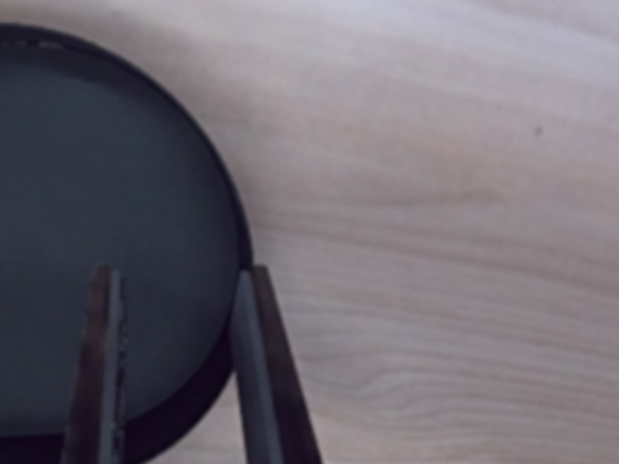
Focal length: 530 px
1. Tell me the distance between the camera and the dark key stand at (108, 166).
6.7in
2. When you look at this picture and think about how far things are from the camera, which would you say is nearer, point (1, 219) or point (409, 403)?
point (1, 219)
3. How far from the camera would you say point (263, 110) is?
7.0in
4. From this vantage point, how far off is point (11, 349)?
7.0in
